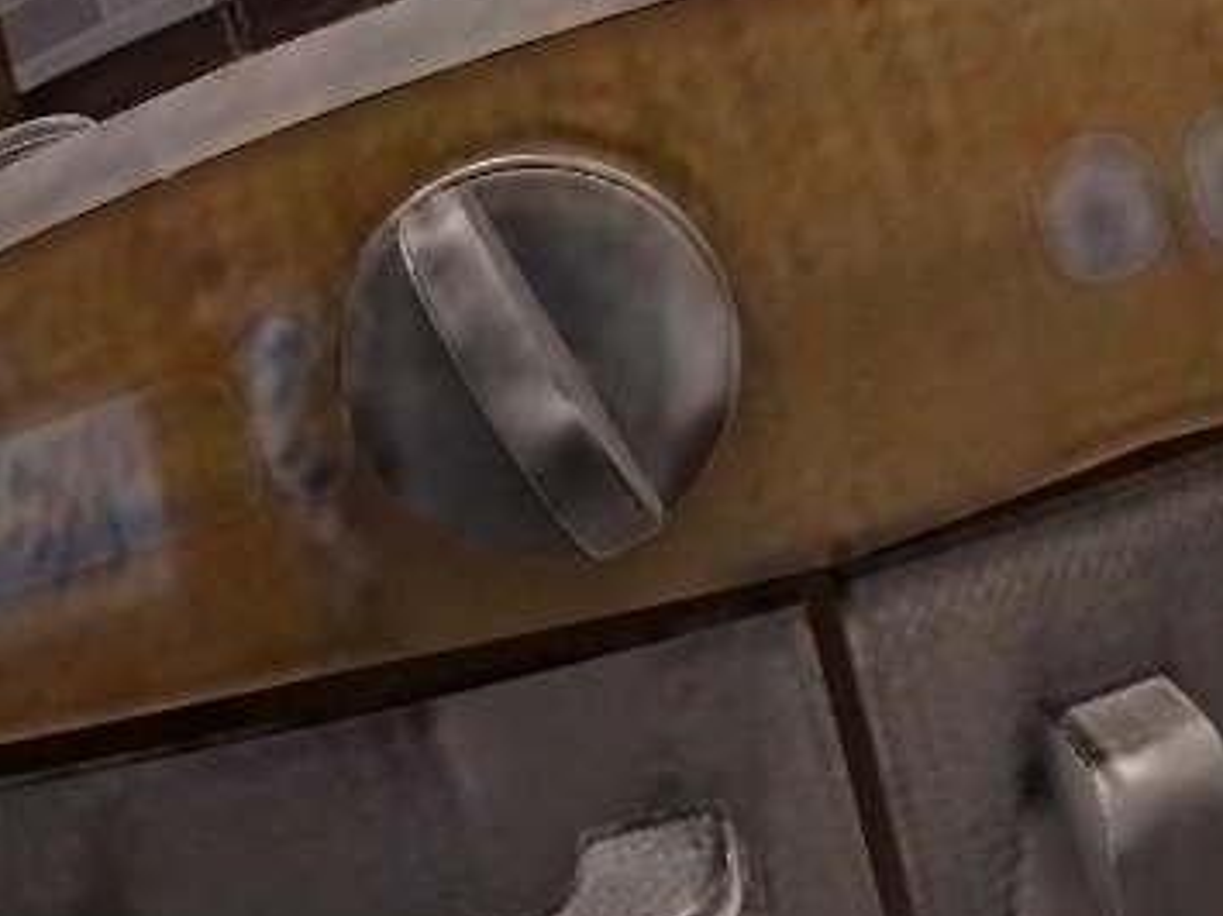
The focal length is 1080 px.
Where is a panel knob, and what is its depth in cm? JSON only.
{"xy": [549, 387], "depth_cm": 11.9}
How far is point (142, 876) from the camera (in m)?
0.174
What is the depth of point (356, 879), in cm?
17.1
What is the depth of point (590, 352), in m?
0.140
